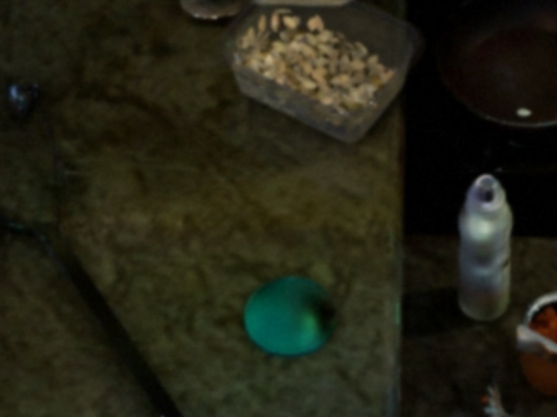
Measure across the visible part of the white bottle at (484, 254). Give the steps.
True size ≈ 5.0 cm
Edges: (459, 254), (509, 254)
Size in the image = 509 - 459 = 50 px
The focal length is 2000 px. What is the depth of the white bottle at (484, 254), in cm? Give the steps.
Depth = focal length · true size / size in the image = 2000 · 5.0 / 50 = 200.0 cm
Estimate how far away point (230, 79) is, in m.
2.057
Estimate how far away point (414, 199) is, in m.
2.157
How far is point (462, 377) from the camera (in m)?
2.019
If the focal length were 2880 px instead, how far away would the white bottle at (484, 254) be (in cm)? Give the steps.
Depth = focal length · true size / size in the image = 2880 · 5.0 / 50 = 288.0 cm
